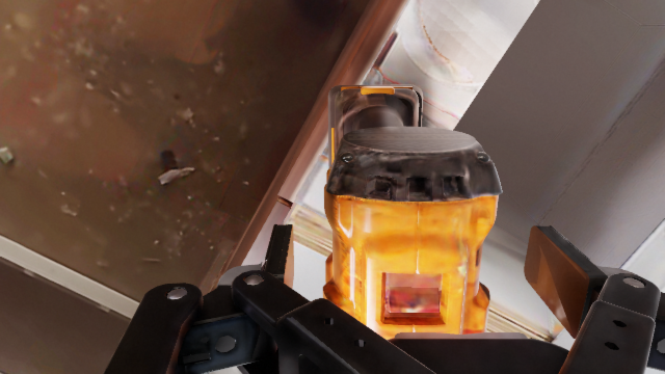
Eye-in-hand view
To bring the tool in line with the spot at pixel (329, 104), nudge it left.
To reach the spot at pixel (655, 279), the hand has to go right.
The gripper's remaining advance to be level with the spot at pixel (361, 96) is 153mm.
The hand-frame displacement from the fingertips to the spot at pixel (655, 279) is 222mm to the right, 103mm down and 135mm forward.
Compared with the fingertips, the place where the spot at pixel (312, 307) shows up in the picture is lower.
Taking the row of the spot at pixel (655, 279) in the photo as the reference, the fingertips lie above it.
